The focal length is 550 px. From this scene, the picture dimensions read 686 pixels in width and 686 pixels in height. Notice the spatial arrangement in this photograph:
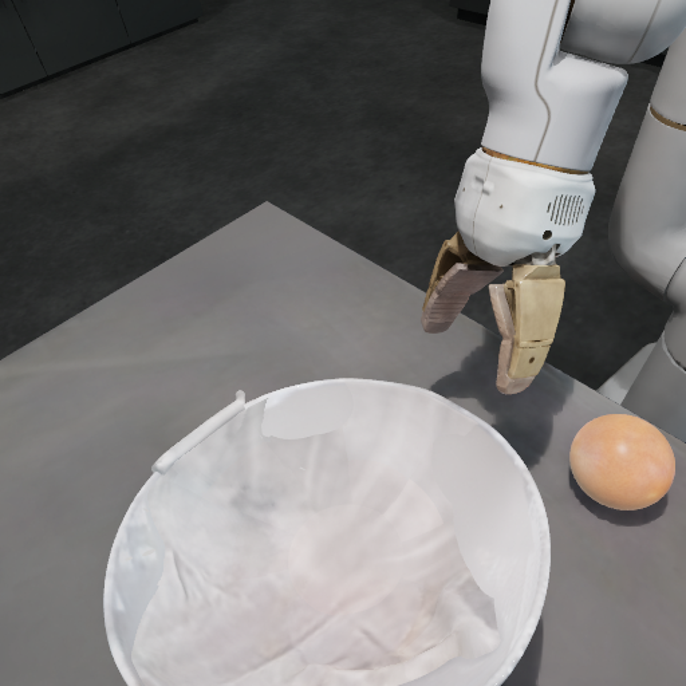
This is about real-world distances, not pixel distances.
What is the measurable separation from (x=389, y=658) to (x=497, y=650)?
10.3 centimetres

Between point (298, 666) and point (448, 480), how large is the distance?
190 mm

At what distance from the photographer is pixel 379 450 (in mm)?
528

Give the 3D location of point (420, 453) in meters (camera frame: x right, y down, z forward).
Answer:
(0.071, 0.102, 0.511)

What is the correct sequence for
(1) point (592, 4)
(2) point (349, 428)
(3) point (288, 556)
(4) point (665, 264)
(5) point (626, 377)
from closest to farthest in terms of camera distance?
(1) point (592, 4) < (3) point (288, 556) < (2) point (349, 428) < (4) point (665, 264) < (5) point (626, 377)

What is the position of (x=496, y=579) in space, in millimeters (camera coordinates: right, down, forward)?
(111, 171, 400)

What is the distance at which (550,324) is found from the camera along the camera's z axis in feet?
1.351

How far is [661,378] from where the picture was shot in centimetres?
88.9

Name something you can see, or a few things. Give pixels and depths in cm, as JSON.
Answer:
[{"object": "orange", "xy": [619, 452], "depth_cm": 47.1}, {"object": "white bowl", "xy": [500, 484], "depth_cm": 43.8}, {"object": "white cloth", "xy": [256, 615], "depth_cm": 44.1}]

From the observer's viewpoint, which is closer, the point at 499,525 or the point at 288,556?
the point at 499,525

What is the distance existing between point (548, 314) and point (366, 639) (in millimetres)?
282

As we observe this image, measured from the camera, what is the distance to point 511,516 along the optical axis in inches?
16.35

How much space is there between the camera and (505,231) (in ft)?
1.256

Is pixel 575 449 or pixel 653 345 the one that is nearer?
pixel 575 449

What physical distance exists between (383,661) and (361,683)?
0.026 meters

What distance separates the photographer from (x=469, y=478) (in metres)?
0.471

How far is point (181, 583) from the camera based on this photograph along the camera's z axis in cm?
42.9

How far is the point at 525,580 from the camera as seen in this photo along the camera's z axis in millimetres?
360
